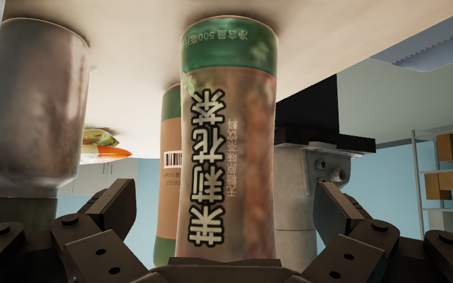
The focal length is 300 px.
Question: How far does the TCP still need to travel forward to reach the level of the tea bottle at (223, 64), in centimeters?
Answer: 3.7 centimeters

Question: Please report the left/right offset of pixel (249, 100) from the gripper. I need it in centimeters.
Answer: 1.3 centimeters to the right

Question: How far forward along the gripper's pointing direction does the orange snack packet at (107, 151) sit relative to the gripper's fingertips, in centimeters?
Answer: 34.9 centimeters

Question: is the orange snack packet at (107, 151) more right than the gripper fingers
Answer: no

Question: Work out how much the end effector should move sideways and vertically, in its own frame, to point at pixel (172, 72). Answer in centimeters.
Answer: 4.7 centimeters to the left, then 5.4 centimeters up

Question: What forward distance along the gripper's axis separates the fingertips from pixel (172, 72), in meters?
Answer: 0.137 meters

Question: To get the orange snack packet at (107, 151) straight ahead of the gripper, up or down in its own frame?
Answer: down

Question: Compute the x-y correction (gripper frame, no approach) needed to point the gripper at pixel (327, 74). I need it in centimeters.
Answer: 8.9 centimeters to the right, then 5.3 centimeters up

